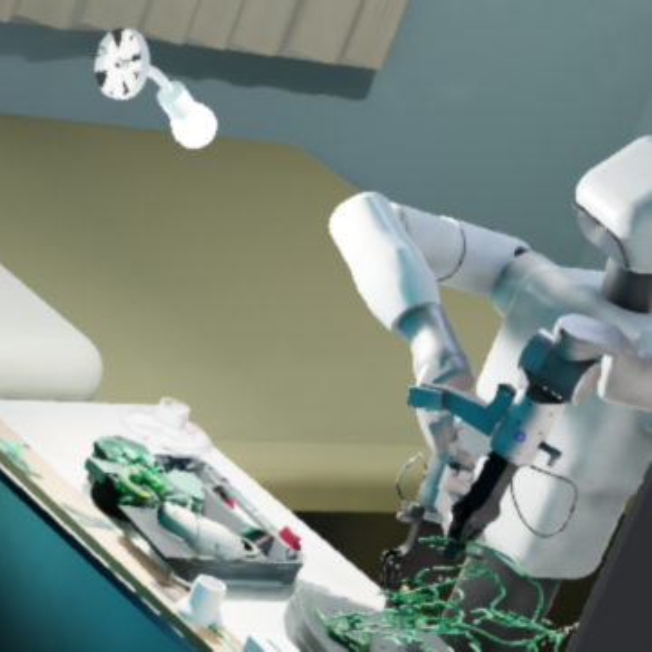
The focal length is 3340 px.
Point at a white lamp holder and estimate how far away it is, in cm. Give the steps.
Position in the image: (143, 421)
Edges: (135, 407), (211, 445)
Apparent span = sqrt((211 - 135)**2 + (445 - 407)**2) = 85 px
Actual span ~ 12.5 cm
Distance = focal length * actual span / apparent span = 3340 * 12.5 / 85 = 491.2 cm
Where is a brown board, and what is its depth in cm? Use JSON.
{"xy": [122, 555], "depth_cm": 433.5}
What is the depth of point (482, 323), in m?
6.16
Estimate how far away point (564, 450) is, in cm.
436.3
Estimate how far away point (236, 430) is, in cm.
522.4
